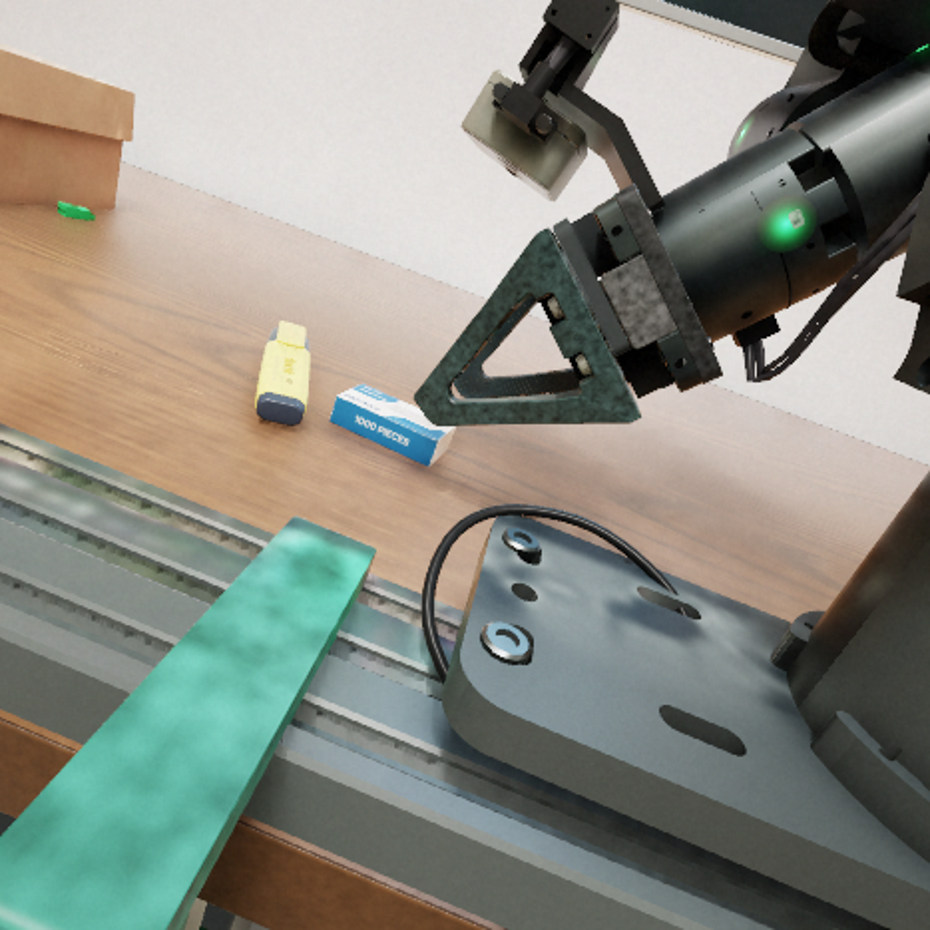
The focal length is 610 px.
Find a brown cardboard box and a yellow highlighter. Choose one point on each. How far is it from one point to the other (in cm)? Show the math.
Brown cardboard box: at (58, 140), depth ≈ 47.9 cm
Yellow highlighter: at (273, 389), depth ≈ 26.9 cm
Gap across the image ≈ 30.9 cm
Depth gap = 47.9 − 26.9 = 21.0 cm
Distance = √(gap across the image² + depth gap²) = √(30.9² + 21.0²) = 37.4 cm
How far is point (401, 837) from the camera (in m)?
0.107
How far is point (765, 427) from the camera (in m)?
0.678
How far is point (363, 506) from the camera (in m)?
0.231
